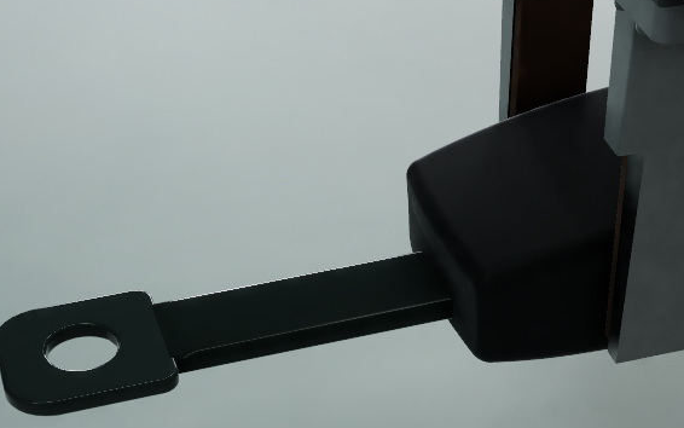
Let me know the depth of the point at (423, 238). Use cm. approx. 34.7 centimetres
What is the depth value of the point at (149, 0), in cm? approx. 55.5 centimetres
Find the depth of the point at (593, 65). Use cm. approx. 52.1 centimetres
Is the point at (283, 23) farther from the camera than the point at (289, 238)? yep
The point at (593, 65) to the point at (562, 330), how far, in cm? approx. 20.7 centimetres
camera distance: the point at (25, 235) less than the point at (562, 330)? nope
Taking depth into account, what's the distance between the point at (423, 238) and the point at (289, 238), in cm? approx. 10.8 centimetres
